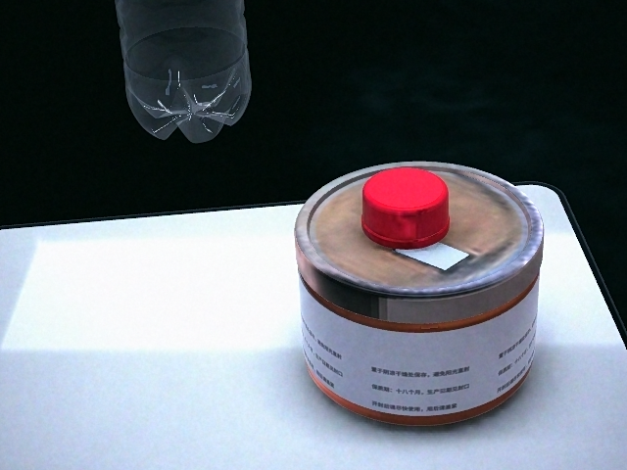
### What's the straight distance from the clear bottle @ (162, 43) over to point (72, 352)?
6.5 in.

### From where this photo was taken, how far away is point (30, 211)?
23.2 in.

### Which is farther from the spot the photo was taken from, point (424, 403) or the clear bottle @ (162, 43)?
The clear bottle @ (162, 43).

